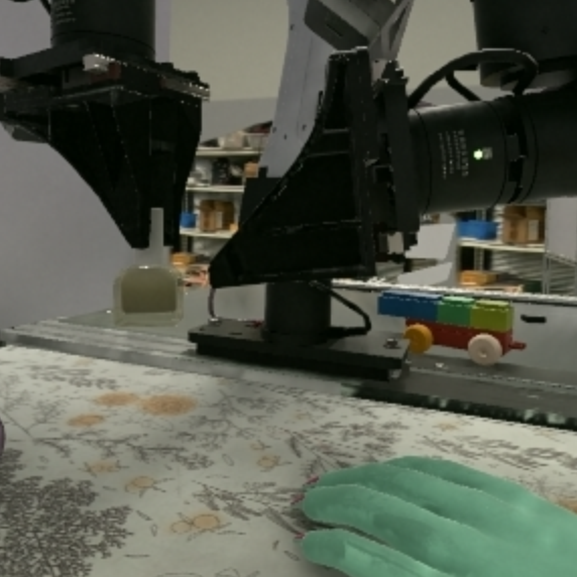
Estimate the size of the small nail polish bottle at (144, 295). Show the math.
Actual size ≈ 3.6 cm
Edges: (113, 295), (183, 295)
Size in the image = 183 - 113 = 70 px
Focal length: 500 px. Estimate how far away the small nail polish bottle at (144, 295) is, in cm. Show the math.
Depth = focal length × actual size / size in the image = 500 × 3.6 / 70 = 25.7 cm
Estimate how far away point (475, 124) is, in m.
0.241
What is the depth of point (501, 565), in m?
0.152
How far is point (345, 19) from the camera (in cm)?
25.4
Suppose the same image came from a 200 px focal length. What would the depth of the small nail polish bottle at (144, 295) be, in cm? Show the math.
Depth = focal length × actual size / size in the image = 200 × 3.6 / 70 = 10.3 cm
